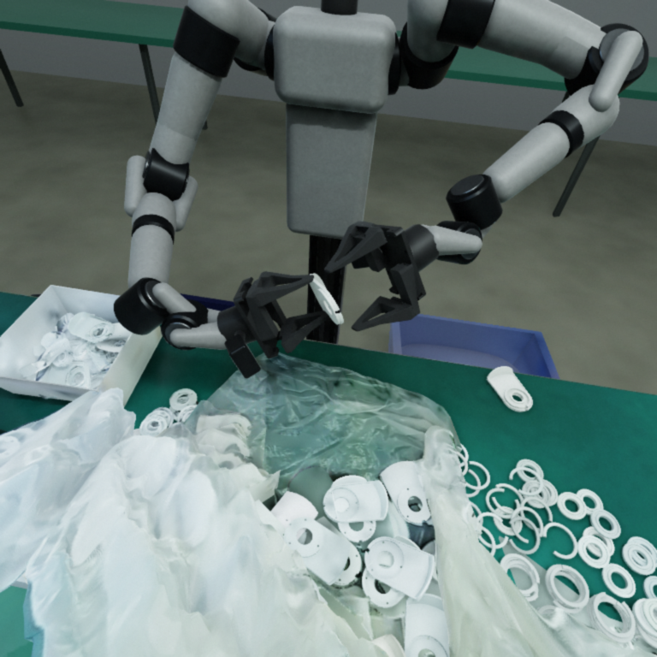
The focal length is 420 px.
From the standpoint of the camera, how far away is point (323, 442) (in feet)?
2.254

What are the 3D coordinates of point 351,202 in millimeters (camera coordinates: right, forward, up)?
(47, 885, 263)

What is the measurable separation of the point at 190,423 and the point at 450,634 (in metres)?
0.448

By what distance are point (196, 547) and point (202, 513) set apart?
0.116 feet

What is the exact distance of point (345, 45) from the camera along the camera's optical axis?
2.189ft

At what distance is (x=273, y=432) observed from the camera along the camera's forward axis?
27.36 inches

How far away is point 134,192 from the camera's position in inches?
27.40

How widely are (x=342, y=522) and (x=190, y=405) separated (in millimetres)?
317

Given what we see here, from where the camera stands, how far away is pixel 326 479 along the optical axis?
644 millimetres

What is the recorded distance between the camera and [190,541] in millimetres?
480

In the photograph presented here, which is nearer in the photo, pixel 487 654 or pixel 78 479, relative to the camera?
pixel 487 654

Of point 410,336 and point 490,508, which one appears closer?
point 490,508

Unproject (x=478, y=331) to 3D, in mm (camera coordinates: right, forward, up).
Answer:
(609, 1720, -12)

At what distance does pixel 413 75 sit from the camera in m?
0.710

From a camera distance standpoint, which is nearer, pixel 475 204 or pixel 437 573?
pixel 437 573

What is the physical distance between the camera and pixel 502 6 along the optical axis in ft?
1.899

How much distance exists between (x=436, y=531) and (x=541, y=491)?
0.200m
